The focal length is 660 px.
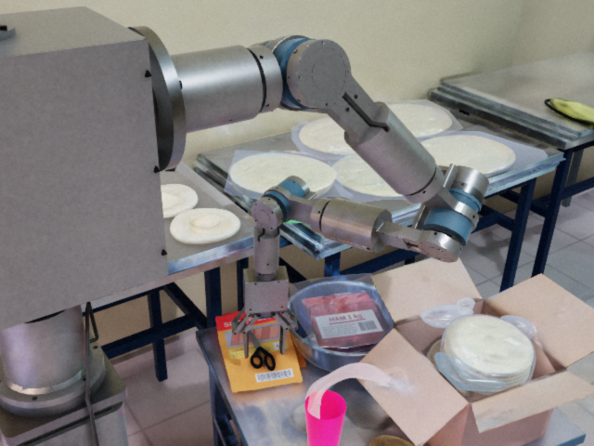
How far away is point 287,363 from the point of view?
4.567 feet

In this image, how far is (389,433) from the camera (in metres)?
1.253

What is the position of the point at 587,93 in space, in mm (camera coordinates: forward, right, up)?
(2386, 1053, 470)

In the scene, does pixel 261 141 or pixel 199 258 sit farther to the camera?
pixel 261 141

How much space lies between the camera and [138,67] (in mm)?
648

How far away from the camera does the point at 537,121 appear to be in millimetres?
2159

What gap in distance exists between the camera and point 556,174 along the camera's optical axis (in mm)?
2204

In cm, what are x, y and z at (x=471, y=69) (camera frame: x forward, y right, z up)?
(253.1, 67.0, 59.1)

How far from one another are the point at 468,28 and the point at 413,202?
5.540 ft

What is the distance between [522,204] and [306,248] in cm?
85.1

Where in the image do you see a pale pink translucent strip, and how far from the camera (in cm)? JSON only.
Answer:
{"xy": [316, 397], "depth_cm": 117.9}

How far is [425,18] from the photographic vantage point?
228.6cm

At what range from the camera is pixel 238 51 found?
794 millimetres

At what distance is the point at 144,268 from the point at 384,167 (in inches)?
13.80

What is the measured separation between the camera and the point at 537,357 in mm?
1227

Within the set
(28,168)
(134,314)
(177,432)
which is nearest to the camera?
(28,168)

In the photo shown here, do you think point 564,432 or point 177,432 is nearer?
point 564,432

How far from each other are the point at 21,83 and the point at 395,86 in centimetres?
188.7
